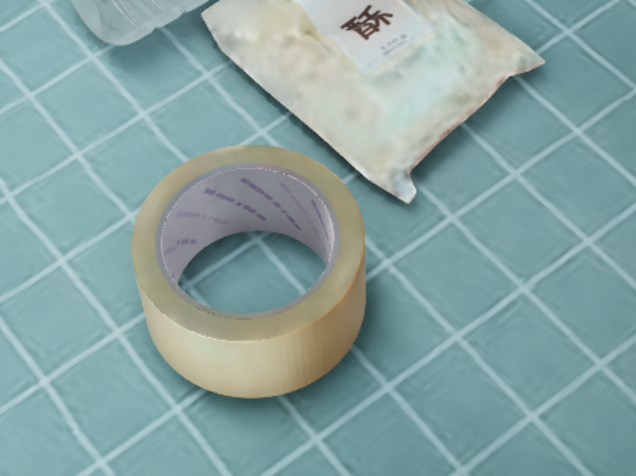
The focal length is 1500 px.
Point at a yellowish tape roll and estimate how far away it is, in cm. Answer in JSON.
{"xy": [257, 347], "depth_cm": 60.1}
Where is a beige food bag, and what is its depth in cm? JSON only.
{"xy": [392, 59], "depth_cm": 70.5}
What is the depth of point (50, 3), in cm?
78.3
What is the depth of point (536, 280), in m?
0.660
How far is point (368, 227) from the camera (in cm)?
68.4
